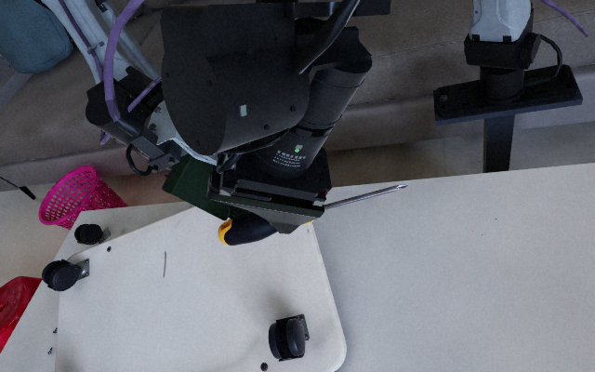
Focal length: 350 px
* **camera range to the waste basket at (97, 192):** 1.338 m.
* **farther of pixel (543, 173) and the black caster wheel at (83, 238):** The black caster wheel at (83, 238).
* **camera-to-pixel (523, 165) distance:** 0.973 m.
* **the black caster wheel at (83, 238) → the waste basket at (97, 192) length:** 0.662 m.
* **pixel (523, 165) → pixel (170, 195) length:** 1.298 m.
